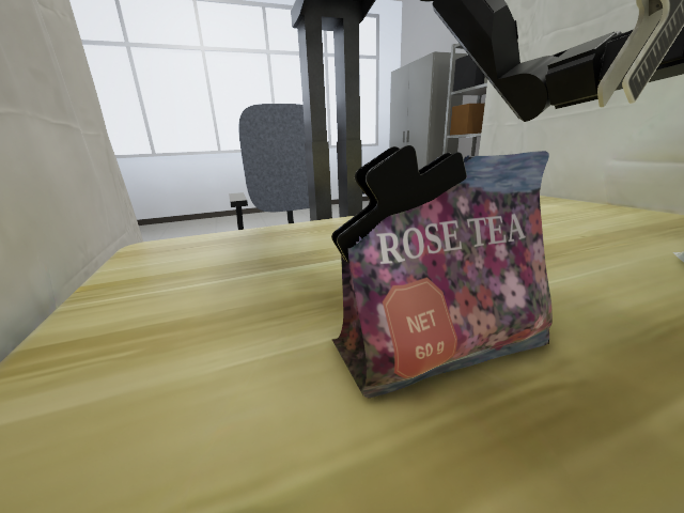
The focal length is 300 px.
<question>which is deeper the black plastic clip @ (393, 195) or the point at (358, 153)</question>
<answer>the point at (358, 153)</answer>
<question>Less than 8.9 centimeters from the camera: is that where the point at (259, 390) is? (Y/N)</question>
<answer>N</answer>
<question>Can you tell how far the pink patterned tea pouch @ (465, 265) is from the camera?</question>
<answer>20.4 centimeters</answer>
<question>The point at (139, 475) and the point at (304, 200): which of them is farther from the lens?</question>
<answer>the point at (304, 200)</answer>
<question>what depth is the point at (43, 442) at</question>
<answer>16.4 centimeters</answer>
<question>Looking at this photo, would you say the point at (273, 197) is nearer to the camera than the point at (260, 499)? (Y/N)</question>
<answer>N</answer>
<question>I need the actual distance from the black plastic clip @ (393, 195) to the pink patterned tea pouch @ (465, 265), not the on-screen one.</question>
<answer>7.2 centimeters</answer>
